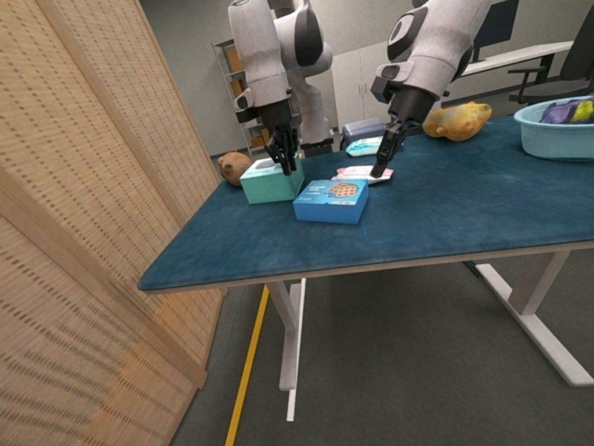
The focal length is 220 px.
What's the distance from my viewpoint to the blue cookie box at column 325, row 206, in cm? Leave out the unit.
52.7
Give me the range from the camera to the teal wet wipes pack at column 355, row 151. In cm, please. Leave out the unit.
85.6
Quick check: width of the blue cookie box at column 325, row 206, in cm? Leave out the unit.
18.6
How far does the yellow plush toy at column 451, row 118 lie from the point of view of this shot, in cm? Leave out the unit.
74.1
